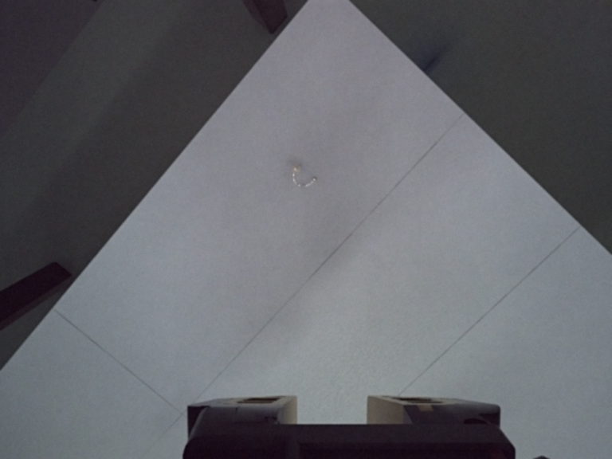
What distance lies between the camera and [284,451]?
0.360 feet

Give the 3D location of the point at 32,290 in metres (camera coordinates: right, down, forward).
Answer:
(-0.458, 0.102, 0.847)

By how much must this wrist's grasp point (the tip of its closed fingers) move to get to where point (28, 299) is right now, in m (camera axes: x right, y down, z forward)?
(-0.461, 0.043, 0.629)

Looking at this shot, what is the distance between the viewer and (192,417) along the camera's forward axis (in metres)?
0.131

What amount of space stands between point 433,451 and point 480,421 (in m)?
0.027

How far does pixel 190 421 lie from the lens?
13.1 centimetres

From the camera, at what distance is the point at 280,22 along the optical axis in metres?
0.846

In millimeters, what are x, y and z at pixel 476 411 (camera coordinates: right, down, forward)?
(44, 47, 131)

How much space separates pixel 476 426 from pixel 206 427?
6.0cm

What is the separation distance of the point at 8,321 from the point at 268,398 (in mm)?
764

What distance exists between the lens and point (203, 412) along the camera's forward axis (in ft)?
0.399

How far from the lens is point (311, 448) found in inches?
4.18

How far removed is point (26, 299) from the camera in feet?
2.694

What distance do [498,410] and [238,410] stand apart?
0.067 meters

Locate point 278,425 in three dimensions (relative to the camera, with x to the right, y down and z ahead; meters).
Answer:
(-0.006, 0.044, 0.114)

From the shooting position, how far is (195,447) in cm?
11.0

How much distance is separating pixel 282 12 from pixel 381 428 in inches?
31.14

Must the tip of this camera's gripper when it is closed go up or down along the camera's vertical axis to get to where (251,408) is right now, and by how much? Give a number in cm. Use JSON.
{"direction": "up", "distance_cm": 2.7}

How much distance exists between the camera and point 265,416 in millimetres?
118

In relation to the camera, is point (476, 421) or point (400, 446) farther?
point (476, 421)

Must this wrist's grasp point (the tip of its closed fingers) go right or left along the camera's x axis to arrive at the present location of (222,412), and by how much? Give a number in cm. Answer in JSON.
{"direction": "left", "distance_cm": 3.0}

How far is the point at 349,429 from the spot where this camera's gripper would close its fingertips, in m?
0.087

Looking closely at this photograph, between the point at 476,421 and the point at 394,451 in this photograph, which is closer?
the point at 394,451
